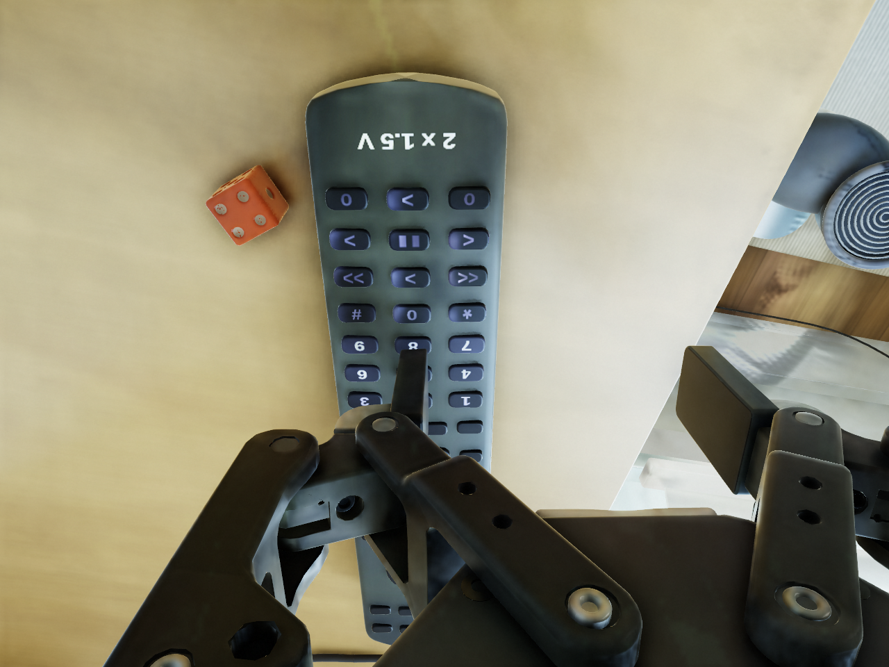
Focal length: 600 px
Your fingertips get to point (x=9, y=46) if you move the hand 13.8 centimetres to the left, 8.4 centimetres up and 1.2 centimetres forward.
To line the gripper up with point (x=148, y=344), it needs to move 12.6 centimetres to the left.
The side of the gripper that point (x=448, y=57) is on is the left.
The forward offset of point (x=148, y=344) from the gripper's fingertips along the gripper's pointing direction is 2.6 centimetres.
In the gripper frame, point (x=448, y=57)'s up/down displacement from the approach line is 8.2 centimetres up.
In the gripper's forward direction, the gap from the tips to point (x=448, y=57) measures 1.2 centimetres.
